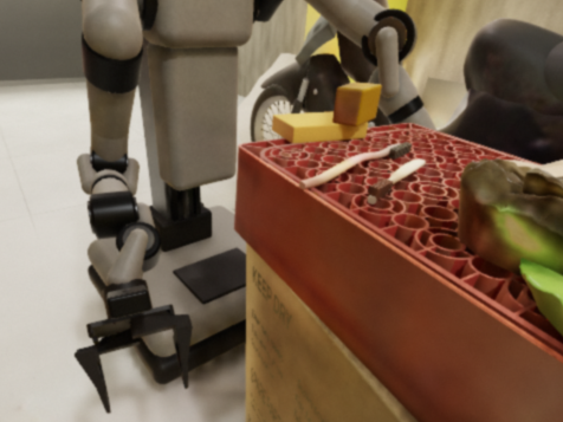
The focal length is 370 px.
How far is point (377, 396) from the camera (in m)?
0.305
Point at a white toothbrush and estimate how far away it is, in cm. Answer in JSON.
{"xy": [382, 184], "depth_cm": 33.0}
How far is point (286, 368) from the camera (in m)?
0.464
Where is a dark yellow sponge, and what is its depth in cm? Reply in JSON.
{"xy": [353, 112], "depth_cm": 45.8}
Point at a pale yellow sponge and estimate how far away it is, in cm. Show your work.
Pixel: (318, 124)
Endpoints: (272, 129), (367, 124)
Span in pixels = √((367 - 272)² + (129 - 124)²) = 95 px
Physical span ≈ 12.6 cm
Depth = focal length · physical span / span in pixels = 370 · 12.6 / 95 = 49.1 cm
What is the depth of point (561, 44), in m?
0.753
